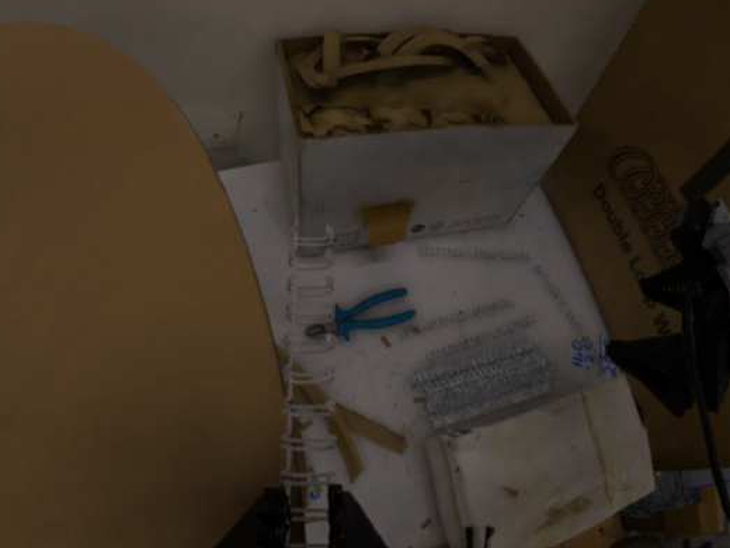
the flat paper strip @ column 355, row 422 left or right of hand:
Right.
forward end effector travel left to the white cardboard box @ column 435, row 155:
14.8 inches.
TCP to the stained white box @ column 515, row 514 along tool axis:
8.8 inches.
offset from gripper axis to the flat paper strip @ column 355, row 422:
1.7 inches to the right / 8.9 inches down.
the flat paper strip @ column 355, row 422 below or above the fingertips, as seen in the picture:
Above.
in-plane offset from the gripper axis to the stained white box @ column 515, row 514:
7.9 inches to the right / 9.9 inches down.
